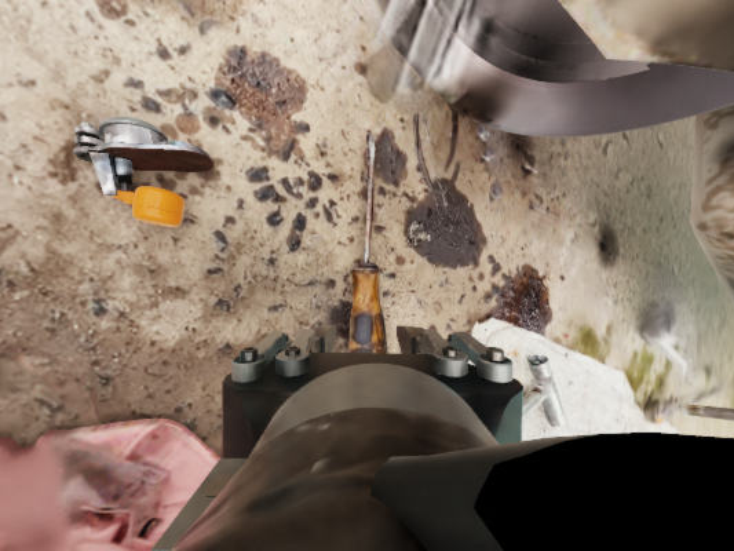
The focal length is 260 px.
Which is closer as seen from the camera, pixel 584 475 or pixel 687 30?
pixel 584 475

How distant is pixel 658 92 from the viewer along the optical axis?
0.222 metres

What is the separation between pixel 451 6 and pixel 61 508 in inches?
18.10

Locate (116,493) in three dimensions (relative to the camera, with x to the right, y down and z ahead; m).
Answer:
(-0.165, 0.144, 0.166)

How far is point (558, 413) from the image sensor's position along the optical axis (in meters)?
0.354

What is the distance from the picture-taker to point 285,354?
8.3 centimetres

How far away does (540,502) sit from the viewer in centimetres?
1.5

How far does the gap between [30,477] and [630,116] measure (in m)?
0.521

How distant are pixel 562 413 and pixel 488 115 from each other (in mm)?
393

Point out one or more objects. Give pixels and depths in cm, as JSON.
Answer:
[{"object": "metal mechanical component", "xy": [127, 150], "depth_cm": 15.0}, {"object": "yellow handled screwdriver", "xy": [368, 342], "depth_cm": 22.4}]

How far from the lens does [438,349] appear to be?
9.1 cm

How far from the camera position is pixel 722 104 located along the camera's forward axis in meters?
0.212

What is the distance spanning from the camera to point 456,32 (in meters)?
0.234

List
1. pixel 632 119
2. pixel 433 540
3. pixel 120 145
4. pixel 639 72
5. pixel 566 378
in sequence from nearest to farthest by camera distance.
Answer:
pixel 433 540, pixel 120 145, pixel 639 72, pixel 632 119, pixel 566 378

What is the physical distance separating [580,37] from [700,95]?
105 millimetres

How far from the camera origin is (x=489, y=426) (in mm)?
66

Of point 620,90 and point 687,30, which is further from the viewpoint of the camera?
point 620,90

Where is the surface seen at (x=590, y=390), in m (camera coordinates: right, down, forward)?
(0.366, 0.190, 0.431)
